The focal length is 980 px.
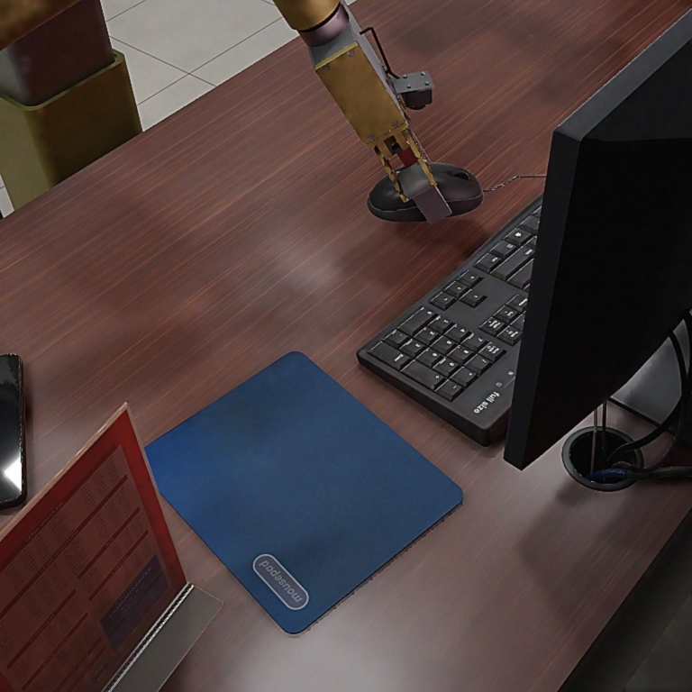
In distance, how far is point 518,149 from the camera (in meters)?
1.074

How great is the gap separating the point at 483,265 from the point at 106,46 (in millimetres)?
512

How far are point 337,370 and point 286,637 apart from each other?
0.253 metres

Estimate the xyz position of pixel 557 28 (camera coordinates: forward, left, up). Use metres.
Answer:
(1.241, -0.267, 0.401)

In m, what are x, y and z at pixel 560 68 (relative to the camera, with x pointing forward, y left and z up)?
(1.177, -0.258, 0.332)

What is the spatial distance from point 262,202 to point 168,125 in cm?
18.8

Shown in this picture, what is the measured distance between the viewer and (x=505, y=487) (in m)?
0.775

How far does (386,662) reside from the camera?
0.682m

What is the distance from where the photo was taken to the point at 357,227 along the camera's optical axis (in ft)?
3.274

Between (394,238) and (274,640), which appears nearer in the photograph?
(274,640)

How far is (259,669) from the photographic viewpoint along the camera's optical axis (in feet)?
2.239

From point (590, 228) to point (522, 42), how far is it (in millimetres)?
760

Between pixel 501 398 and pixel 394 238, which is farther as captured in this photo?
pixel 394 238

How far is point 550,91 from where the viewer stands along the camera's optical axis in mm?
1146

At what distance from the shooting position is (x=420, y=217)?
92.7 centimetres

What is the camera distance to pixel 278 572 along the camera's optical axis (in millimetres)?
730

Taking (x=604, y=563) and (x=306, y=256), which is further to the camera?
(x=306, y=256)
